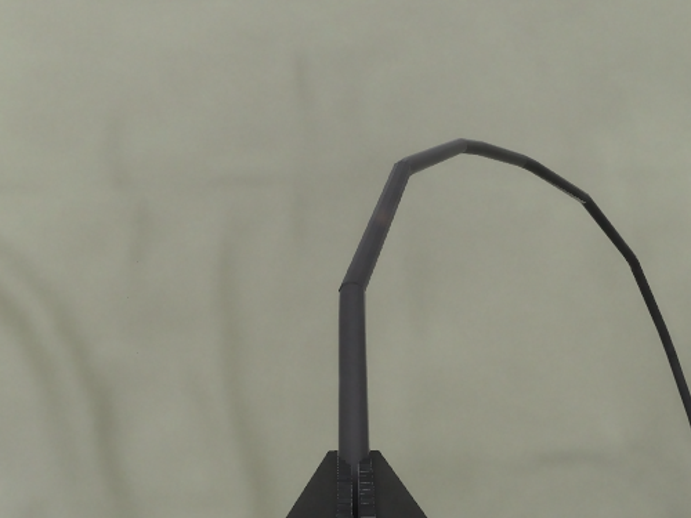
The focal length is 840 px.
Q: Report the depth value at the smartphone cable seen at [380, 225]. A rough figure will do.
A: Depth: 15 centimetres.
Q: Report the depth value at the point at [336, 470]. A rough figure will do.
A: Depth: 10 centimetres.
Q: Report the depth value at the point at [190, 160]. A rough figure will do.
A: Depth: 49 centimetres.
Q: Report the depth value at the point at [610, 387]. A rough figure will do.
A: Depth: 43 centimetres.
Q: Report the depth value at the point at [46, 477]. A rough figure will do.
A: Depth: 38 centimetres.
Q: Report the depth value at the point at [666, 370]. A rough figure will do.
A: Depth: 44 centimetres.
